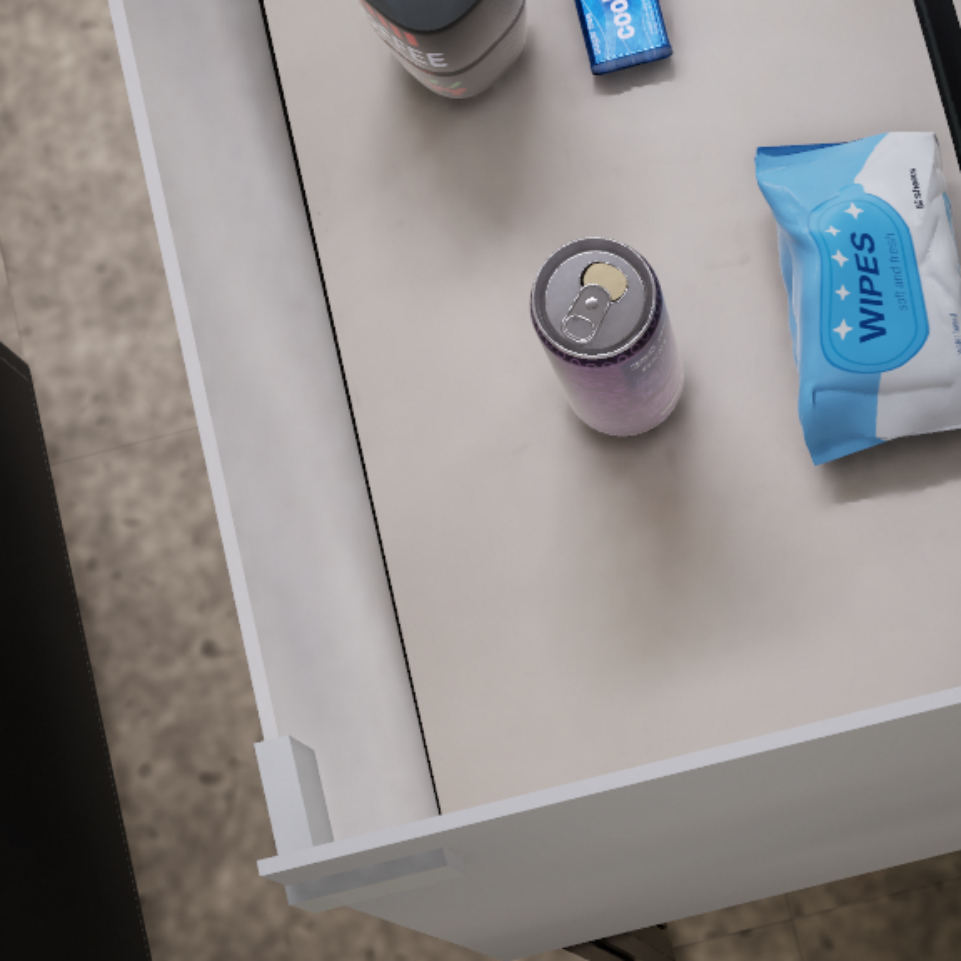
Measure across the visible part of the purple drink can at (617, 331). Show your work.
Actual span ≈ 5.6 cm
Edge pixels: (550, 363), (667, 309)
Span in pixels = √((667 − 550)² + (363 − 309)²) = 129 px
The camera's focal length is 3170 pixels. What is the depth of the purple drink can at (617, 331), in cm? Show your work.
Depth = focal length × actual span ÷ span in pixels = 3170 × 5.6 ÷ 129 = 137.6 cm
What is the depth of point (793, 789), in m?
1.133
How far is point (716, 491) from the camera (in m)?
1.466
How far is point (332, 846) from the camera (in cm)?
100.2
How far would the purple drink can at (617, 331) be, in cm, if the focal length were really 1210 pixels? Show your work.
Depth = focal length × actual span ÷ span in pixels = 1210 × 5.6 ÷ 129 = 52.5 cm
